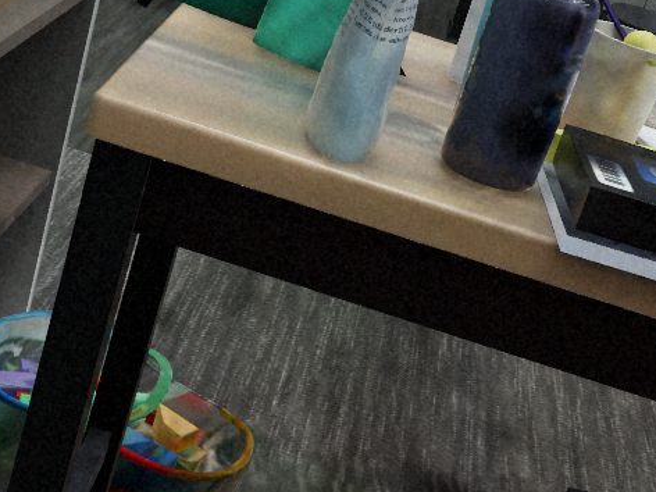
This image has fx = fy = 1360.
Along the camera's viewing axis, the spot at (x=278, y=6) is 4.5 feet out.
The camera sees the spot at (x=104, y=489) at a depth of 6.2 feet.
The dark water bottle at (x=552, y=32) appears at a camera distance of 3.7 feet.
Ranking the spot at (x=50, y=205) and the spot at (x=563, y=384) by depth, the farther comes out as the spot at (x=563, y=384).
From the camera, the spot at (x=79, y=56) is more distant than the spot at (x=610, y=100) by 3.3 feet.
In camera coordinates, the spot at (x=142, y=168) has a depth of 3.7 feet.
